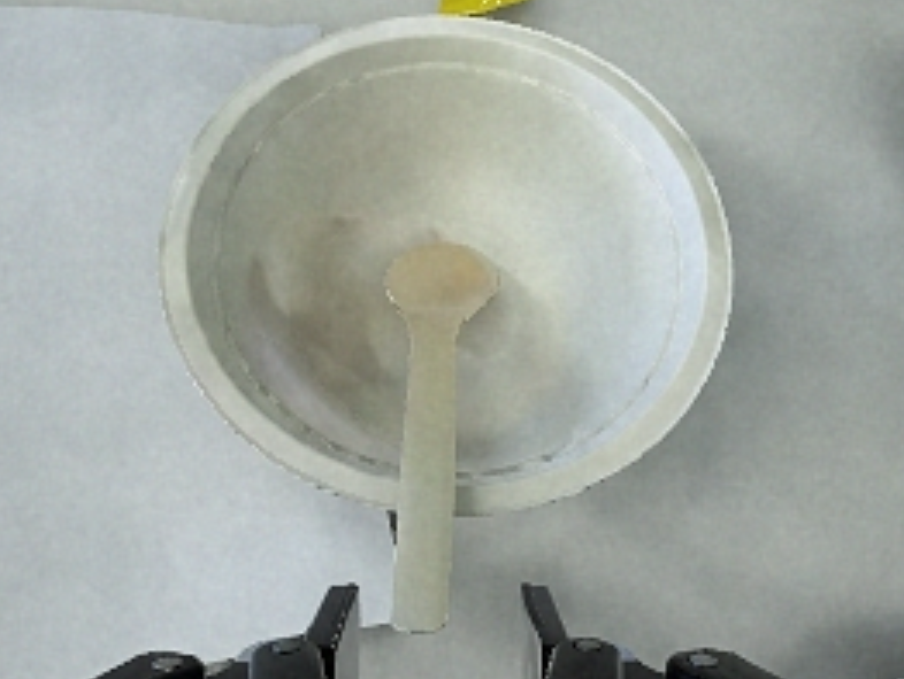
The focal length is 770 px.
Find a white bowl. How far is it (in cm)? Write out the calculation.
Pixel: (277, 346)
Opposite edges: (158, 265), (730, 265)
Size in pixels = 730 - 158 = 572 px
Actual size ≈ 15.3 cm
Distance from the camera = focal length × actual size / size in pixels = 770 × 15.3 / 572 = 20.6 cm
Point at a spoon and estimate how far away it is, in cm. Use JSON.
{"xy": [426, 291], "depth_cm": 25.2}
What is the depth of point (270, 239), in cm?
23.8
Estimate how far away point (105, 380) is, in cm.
24.7
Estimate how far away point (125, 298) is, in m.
0.259
